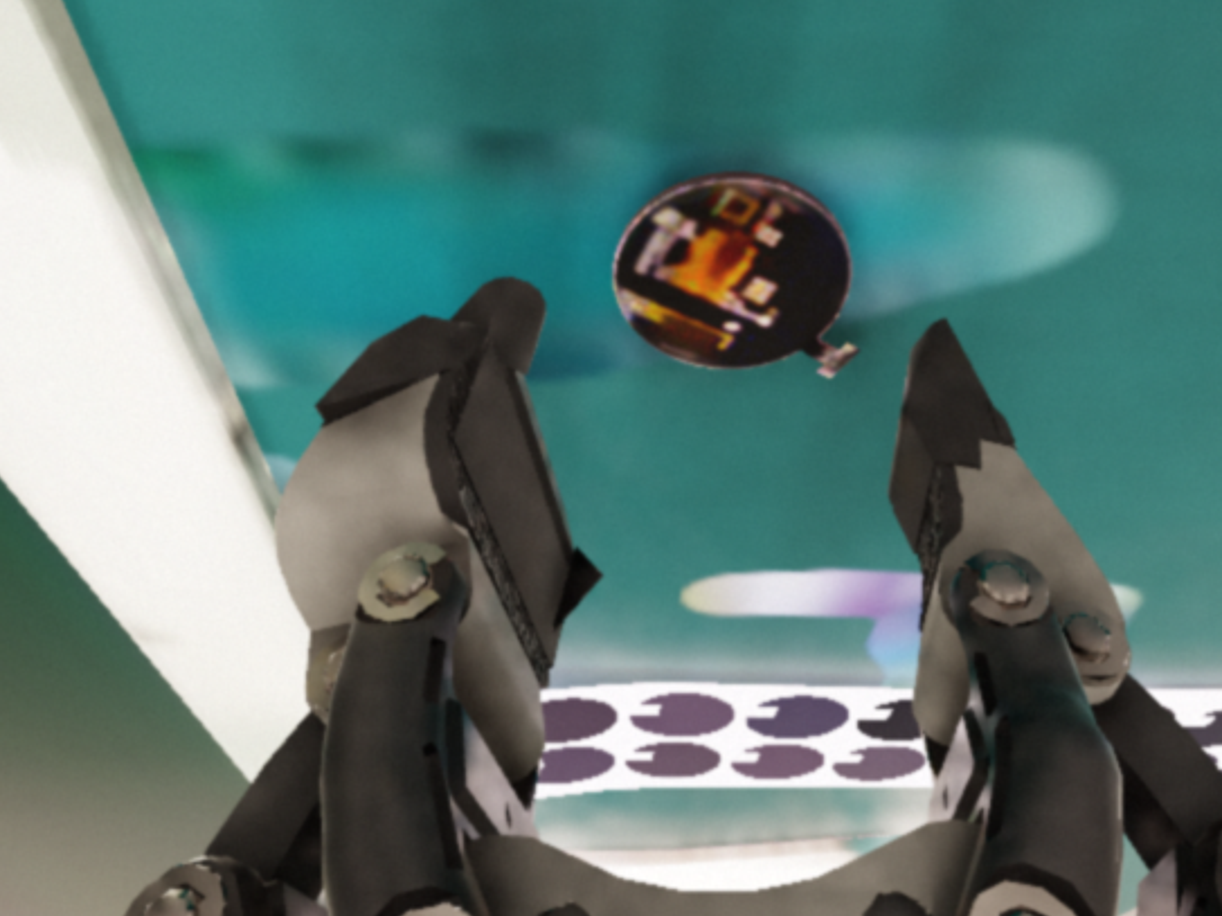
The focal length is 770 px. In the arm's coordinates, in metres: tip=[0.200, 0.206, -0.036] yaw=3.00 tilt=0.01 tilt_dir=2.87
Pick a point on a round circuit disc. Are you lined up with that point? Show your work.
Round circuit disc: at (741, 264)
Going straight down, the gripper lands at: (724, 286)
Offset right in the image ≈ 0.003 m
Offset up in the image ≈ 0.005 m
Image right, in the arm's axes = (cos(yaw), sin(yaw)) = (cos(3.00), sin(3.00)) = (-0.990, 0.141)
Image up, in the arm's axes = (-sin(yaw), cos(yaw)) = (-0.141, -0.990)
Move = offset right × image right + offset up × image up = 0.003 × (-0.990, 0.141) + 0.005 × (-0.141, -0.990) = (-0.004, -0.005) m
Goal = tip + move = (0.200, 0.206) + (-0.004, -0.005) = (0.196, 0.201) m
Length of the move = √((-0.004)² + (-0.005)²) = 0.006 m
Lined up (within 0.02 m)? 0.006 < 0.02, so yes
